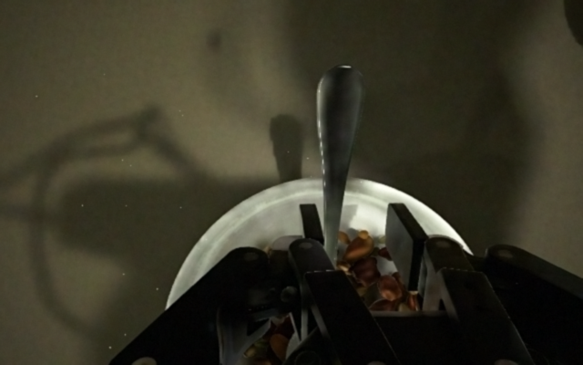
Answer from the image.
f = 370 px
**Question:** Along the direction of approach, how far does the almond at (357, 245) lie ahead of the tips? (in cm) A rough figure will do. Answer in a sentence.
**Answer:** Counting only the direction the gripper points, the almond at (357, 245) is ahead of the jaw tips by 4 cm.

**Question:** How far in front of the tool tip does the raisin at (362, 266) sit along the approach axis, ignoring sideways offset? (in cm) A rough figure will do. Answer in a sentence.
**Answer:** Projected onto the approach axis, the distance from the fingertips to the raisin at (362, 266) comes to 4 cm.

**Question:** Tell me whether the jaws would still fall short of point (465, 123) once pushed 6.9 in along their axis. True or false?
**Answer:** false

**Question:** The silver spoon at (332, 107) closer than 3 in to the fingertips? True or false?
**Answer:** true

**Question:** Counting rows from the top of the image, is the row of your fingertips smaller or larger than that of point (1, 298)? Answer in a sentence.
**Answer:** The row number is smaller for the fingertips.

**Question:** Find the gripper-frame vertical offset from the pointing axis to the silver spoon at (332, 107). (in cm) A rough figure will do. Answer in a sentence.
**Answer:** The gripper's vertical error to the silver spoon at (332, 107), expressed in its own frame, is 5 cm up.

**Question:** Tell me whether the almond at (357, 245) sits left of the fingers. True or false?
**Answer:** false

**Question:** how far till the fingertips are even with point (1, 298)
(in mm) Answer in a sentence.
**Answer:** The approach-axis offset between the TCP and point (1, 298) is 50 mm.

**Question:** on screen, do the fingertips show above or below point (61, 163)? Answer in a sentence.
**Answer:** The fingertips appear below point (61, 163) in the picture.

